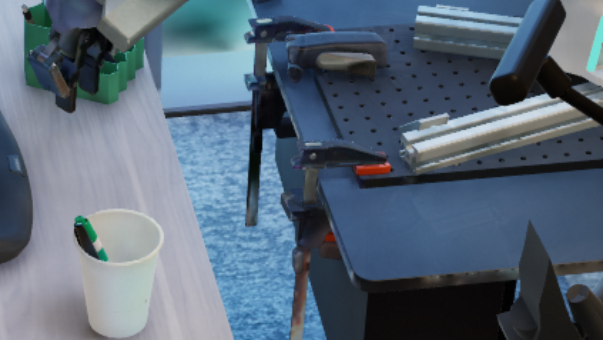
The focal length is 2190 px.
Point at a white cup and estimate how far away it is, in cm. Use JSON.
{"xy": [109, 313], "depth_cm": 219.1}
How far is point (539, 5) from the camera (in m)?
2.084
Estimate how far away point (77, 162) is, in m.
2.459
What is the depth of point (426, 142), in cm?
241.2
